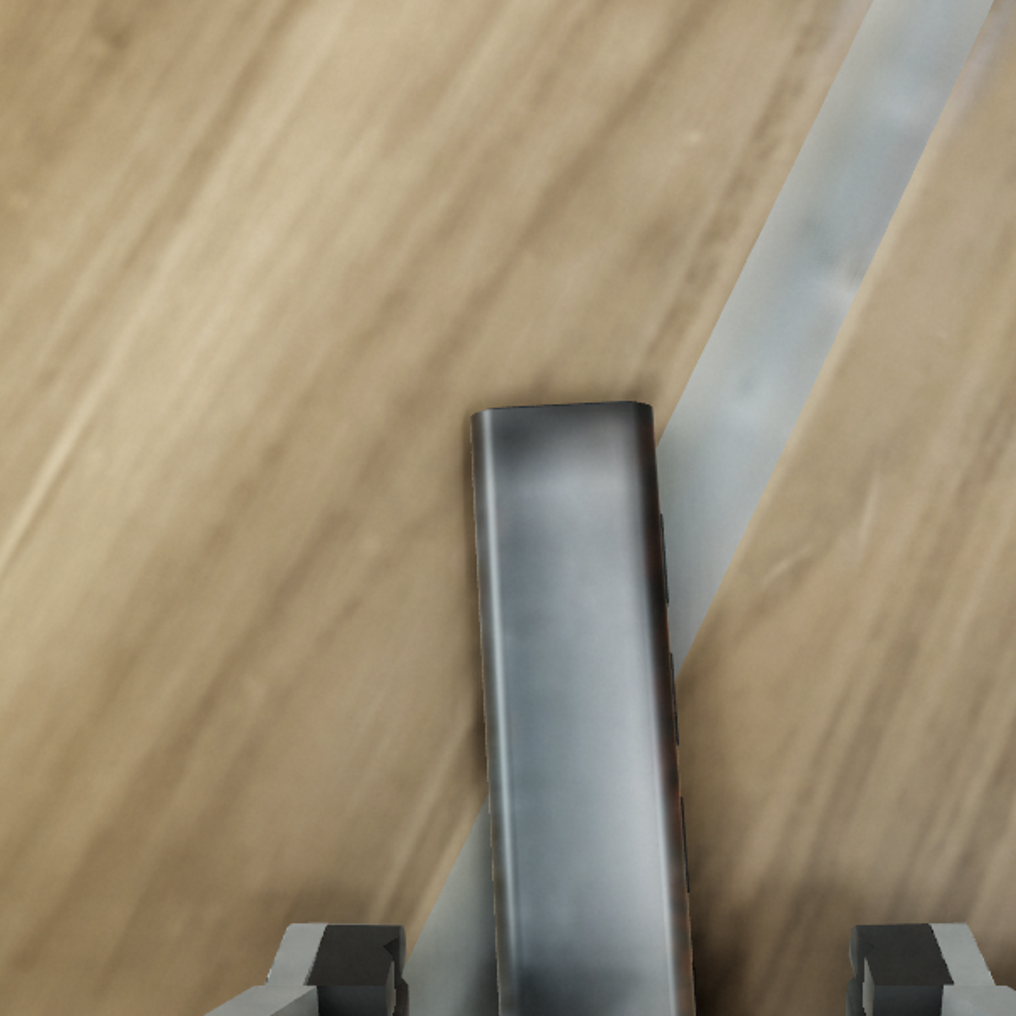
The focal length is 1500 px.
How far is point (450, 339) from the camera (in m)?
0.23
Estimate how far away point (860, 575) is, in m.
0.23
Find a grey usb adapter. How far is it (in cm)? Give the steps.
Location: (615, 816)
Edges: (487, 752), (678, 742)
Span in the image = sqrt((678 - 487)^2 + (752 - 742)^2) = 191 px
Physical span ≈ 2.7 cm
Depth = focal length * physical span / span in the image = 1500 * 2.7 / 191 = 21.2 cm
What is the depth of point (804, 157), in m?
0.24
